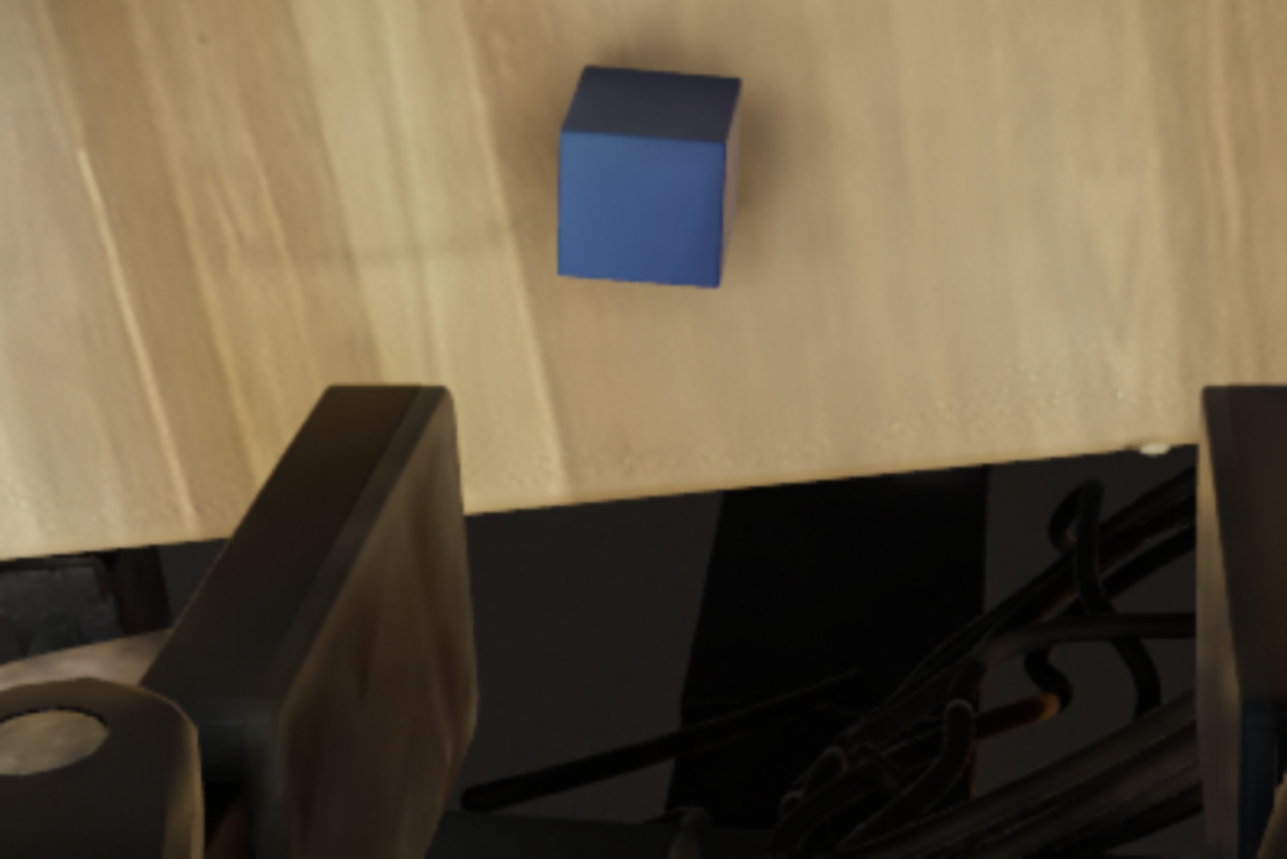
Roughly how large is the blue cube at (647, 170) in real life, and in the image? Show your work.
Physical size ≈ 3.5 cm
Endpoints: (639, 281), (655, 71)
Apparent size = √((655 − 639)² + (281 − 71)²) = 211 px
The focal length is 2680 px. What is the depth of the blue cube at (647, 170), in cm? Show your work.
Depth = focal length × physical size ÷ apparent size = 2680 × 3.5 ÷ 211 = 44.5 cm
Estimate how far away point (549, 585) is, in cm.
135.9
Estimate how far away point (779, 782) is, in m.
0.635
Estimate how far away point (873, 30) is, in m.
0.430
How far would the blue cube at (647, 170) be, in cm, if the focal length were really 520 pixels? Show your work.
Depth = focal length × physical size ÷ apparent size = 520 × 3.5 ÷ 211 = 8.6 cm
